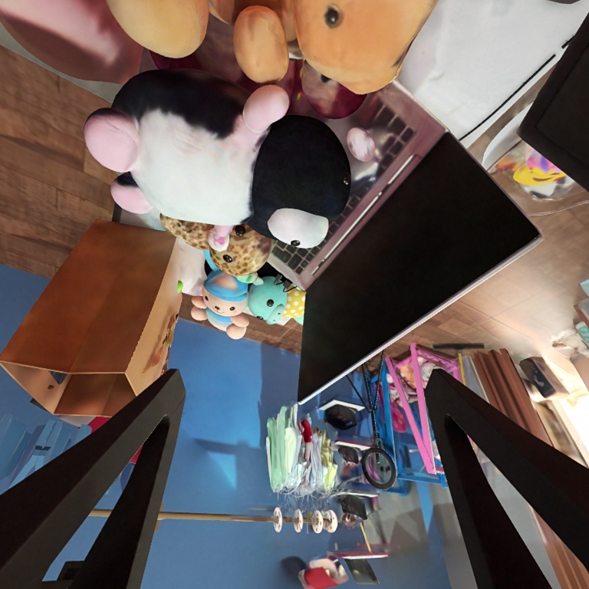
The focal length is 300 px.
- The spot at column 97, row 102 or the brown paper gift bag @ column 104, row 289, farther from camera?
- The spot at column 97, row 102.
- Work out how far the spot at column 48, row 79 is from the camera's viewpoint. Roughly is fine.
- Approximately 104 cm.
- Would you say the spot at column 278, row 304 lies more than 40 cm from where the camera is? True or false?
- True.
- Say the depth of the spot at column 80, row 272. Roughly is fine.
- Approximately 50 cm.
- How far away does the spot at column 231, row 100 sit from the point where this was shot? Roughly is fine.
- Approximately 26 cm.
